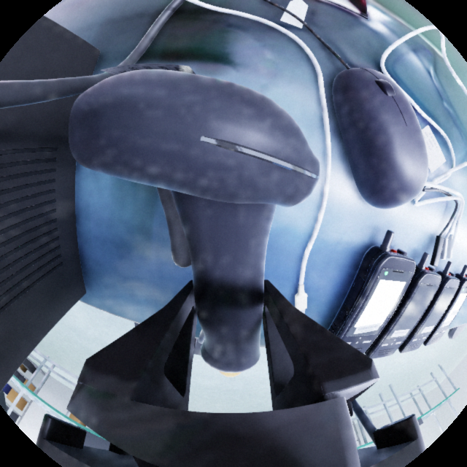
Operator: Check: the cable plug at (303, 302) lies to the left of the end effector?
(A) No (B) Yes
Robot: (A) No
Operator: How far to go forward till I'm level with the white cable at (324, 106)?
(A) 5.8 cm (B) 18.3 cm (C) 10.3 cm
Robot: (A) 5.8 cm
Operator: Quick check: fingertips to the cable plug at (303, 302), along the approach axis, how far?
(A) 0.9 cm (B) 2.7 cm (C) 1.5 cm
Robot: (B) 2.7 cm
